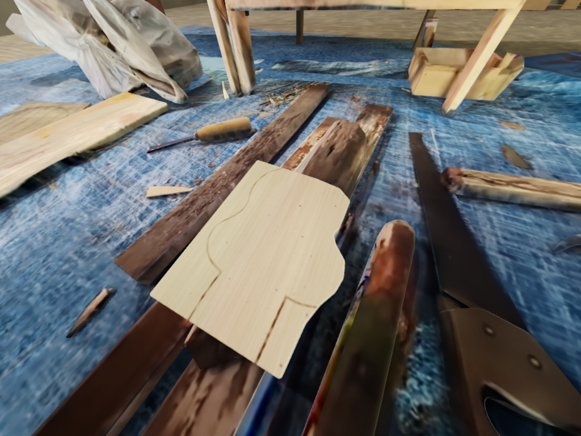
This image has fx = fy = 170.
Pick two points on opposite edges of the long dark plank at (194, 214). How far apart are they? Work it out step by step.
Physical size ≈ 47.1 cm
Endpoints: (128, 274), (312, 111)
Size in the image = √((312 - 128)² + (274 - 111)²) = 246 px
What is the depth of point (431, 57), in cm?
53.4
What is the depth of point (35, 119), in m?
0.427
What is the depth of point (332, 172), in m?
0.235
